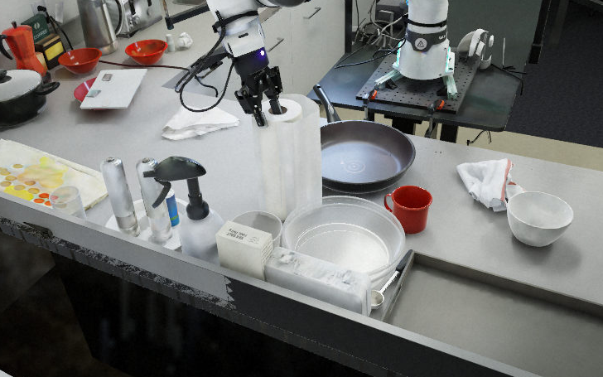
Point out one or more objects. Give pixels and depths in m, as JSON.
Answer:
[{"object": "white napkin", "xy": [184, 122], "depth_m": 1.726}, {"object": "kettle", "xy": [93, 7], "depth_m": 2.132}, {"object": "clear drinking cup", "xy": [73, 202], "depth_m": 1.266}, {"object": "dark frying pan", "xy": [361, 157], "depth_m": 1.573}]

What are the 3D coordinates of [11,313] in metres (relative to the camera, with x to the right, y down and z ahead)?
(-1.263, 0.545, 2.326)

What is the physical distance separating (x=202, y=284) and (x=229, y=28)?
529mm

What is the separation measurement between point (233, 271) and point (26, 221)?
0.628 metres

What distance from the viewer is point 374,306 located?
1116 millimetres

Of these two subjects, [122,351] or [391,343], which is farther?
[122,351]

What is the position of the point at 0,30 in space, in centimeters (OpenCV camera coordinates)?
(-113.7, -59.9, 202.0)

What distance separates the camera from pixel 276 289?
1.050 meters

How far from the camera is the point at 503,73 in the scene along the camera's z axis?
186.6 centimetres

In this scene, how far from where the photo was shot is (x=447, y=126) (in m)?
2.864

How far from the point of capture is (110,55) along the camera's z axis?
2248 mm

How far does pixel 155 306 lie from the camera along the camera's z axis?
1585mm

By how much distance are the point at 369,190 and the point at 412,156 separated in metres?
0.160

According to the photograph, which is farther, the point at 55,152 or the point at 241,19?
the point at 55,152

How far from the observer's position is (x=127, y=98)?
1.812m

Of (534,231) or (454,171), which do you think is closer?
(534,231)

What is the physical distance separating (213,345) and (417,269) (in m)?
0.664

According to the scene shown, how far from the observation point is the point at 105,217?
1393 mm
